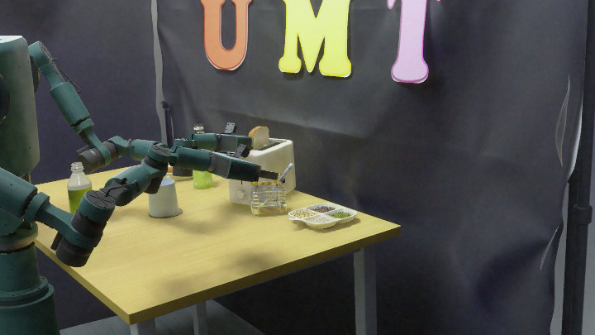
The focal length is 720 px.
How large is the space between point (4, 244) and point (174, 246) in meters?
0.405

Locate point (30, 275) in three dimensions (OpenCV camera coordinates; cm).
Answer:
(-64.9, 26.3, 174.4)

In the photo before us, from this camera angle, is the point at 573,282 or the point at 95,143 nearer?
the point at 573,282

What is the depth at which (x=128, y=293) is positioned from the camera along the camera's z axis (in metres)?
1.577

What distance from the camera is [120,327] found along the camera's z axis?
3.076 meters

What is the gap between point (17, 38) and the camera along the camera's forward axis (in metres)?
1.662

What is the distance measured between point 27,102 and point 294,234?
28.88 inches

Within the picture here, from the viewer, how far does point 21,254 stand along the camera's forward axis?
1719 mm

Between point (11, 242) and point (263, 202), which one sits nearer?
point (11, 242)

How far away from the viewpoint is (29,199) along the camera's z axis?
4.241ft

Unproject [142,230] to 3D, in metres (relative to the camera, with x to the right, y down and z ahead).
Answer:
(-0.428, 0.173, 1.984)

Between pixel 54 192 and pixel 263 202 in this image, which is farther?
pixel 54 192

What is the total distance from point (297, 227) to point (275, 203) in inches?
7.84

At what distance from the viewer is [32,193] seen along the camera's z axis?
4.271ft

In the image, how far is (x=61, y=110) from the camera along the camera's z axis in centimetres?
202.0

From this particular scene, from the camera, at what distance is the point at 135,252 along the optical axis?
5.965ft

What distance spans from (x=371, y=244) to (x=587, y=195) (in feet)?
1.990
